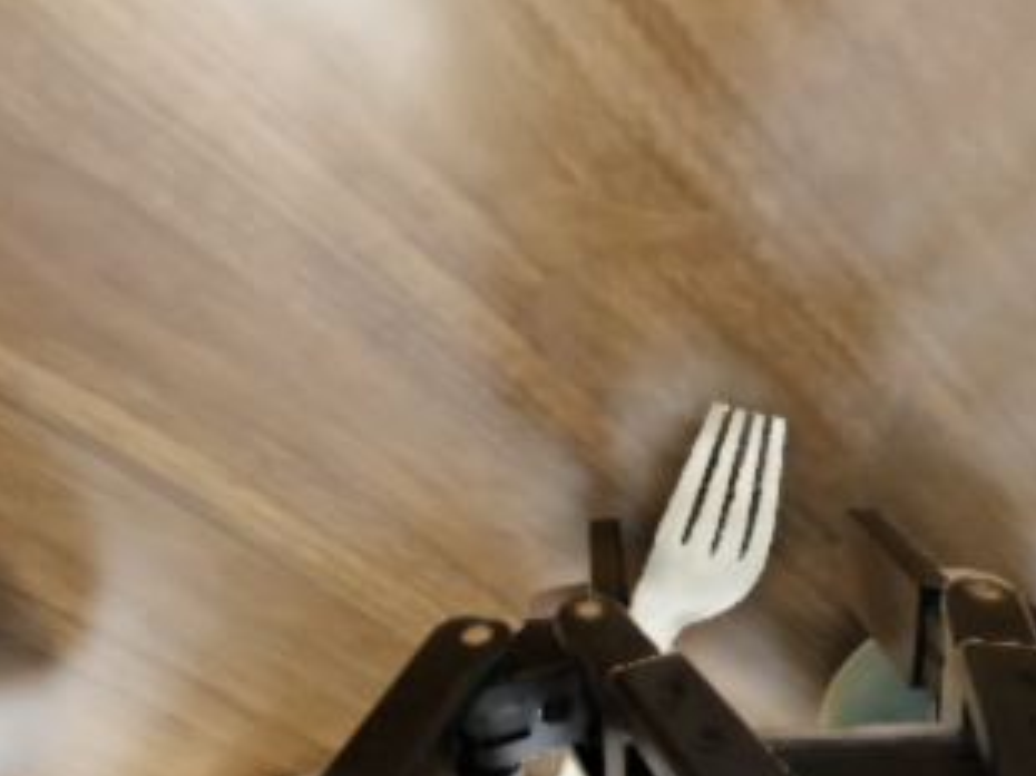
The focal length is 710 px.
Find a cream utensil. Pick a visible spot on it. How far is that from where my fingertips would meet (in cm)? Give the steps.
Where the fingertips would meet: at (727, 549), depth ~ 16.8 cm
Cream utensil: at (710, 587), depth ~ 16.5 cm
Ahead = object depth - fingertip depth = 16.5 - 16.8 = -0.3 cm
Right of the fingertips ~ -0.4 cm
Down from the fingertips ~ 0.8 cm
Distance = sqrt(ahead**2 + right**2 + down**2) = sqrt((-0.3)**2 + (-0.4)**2 + 0.8**2) = 0.9 cm
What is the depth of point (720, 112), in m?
0.129
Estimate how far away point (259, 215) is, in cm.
13.7
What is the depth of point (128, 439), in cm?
16.1
